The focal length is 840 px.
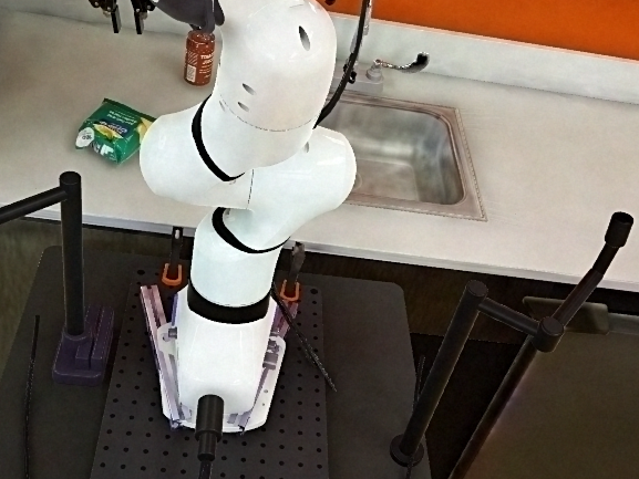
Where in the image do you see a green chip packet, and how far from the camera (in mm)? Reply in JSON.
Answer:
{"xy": [120, 131], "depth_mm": 1466}

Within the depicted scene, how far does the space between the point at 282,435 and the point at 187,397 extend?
142 millimetres

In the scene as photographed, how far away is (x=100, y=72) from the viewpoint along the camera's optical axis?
1.66 meters

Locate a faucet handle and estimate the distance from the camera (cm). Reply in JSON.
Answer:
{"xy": [379, 64], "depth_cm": 176.2}

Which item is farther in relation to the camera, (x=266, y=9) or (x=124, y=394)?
(x=124, y=394)

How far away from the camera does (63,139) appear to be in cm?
149.2

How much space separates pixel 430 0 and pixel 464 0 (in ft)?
0.24

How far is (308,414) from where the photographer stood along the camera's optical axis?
117.7 centimetres

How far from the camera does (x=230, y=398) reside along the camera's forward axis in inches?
43.45

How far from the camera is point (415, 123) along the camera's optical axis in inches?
70.94

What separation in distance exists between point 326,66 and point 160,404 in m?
0.59

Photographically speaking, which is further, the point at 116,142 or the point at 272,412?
the point at 116,142

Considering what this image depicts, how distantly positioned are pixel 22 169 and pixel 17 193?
0.06 metres

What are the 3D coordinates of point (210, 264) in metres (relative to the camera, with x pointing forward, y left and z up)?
(1.051, 0.136, -0.032)

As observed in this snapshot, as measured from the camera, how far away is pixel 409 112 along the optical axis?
1.78 metres

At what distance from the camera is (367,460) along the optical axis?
1151 millimetres

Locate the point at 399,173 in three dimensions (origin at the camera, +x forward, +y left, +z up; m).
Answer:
(1.799, -0.171, 0.143)

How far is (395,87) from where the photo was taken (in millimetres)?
1826

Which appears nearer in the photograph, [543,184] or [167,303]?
[167,303]
